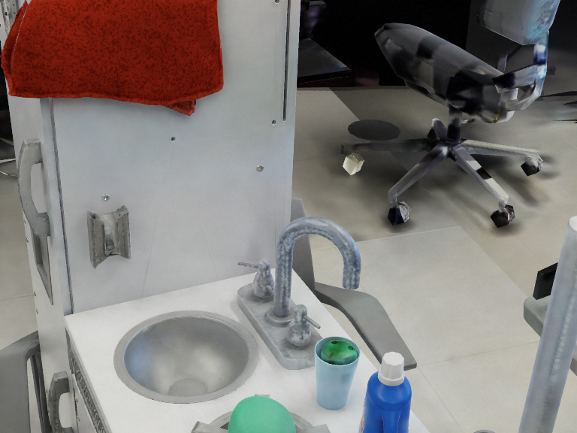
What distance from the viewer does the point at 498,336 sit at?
2.502 meters

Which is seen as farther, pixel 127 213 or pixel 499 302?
pixel 499 302

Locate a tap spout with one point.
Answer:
(334,234)

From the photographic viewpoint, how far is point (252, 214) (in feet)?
3.724

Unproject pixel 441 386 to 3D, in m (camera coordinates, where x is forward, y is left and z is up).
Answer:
(2.316, -0.394, -0.437)

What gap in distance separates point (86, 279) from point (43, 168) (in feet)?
0.484

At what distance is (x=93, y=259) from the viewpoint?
41.17 inches

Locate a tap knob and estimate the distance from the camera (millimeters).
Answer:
(303, 333), 1013 millimeters

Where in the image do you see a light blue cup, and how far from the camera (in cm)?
[331,380], 93.3 cm

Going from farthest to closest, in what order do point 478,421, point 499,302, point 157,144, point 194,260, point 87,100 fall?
1. point 499,302
2. point 478,421
3. point 194,260
4. point 157,144
5. point 87,100

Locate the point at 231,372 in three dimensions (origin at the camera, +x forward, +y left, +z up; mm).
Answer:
(1063, 68, -185)

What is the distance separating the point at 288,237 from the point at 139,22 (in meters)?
0.281

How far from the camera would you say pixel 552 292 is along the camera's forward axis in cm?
63.4

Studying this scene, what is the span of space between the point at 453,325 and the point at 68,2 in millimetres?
1858

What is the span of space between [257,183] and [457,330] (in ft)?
5.043

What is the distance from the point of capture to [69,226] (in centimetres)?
102.9

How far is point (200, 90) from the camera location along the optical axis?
98.3 cm

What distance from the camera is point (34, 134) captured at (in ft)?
3.358

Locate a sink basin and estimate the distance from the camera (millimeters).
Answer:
(177, 355), 1090 millimeters

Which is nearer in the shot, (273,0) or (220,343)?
(273,0)

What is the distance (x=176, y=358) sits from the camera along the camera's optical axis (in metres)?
1.089
